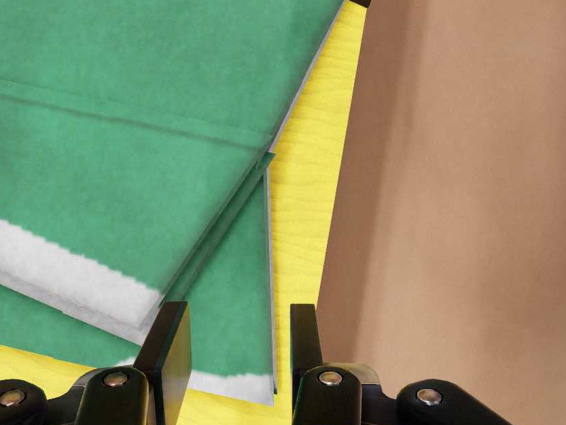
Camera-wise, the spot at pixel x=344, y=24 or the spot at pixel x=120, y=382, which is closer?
The spot at pixel x=120, y=382
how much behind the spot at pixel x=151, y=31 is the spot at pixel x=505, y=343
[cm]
About 7.2 cm
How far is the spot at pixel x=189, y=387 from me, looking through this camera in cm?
About 19.7 cm
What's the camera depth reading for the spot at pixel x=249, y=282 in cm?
About 19.8 cm
